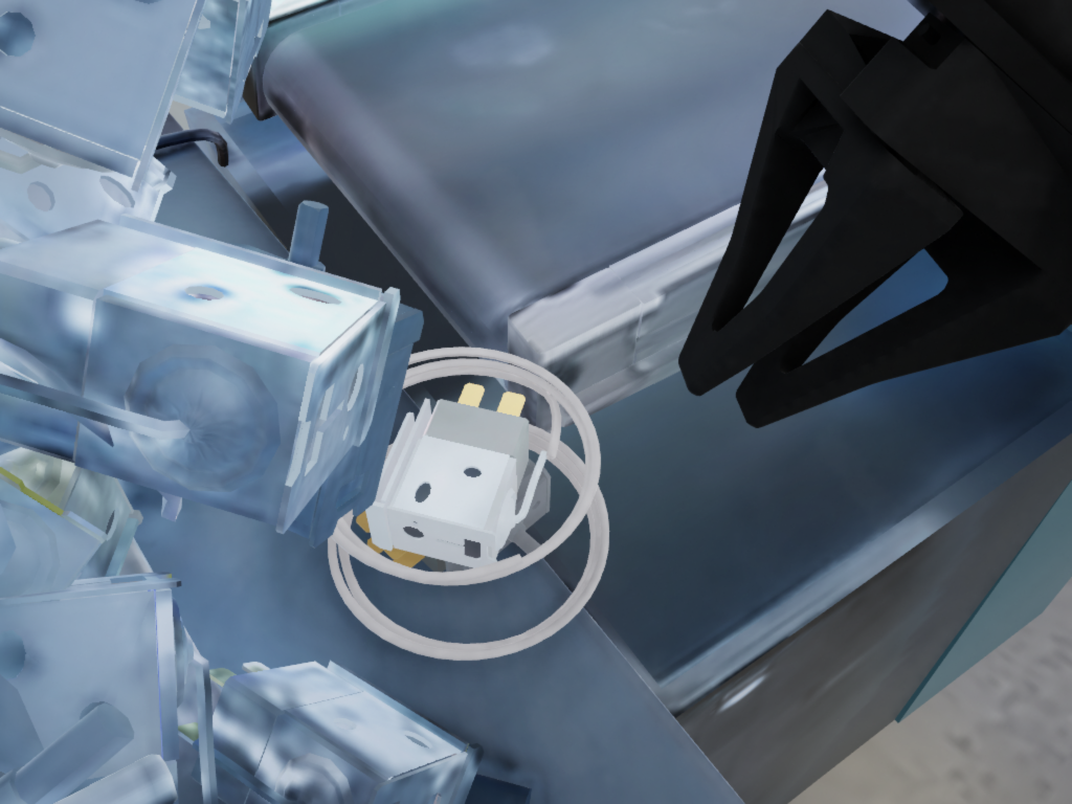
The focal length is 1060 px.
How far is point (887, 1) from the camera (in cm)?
47.4
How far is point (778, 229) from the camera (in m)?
0.25
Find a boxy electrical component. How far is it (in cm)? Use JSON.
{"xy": [474, 486], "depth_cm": 30.1}
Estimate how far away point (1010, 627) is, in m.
1.09
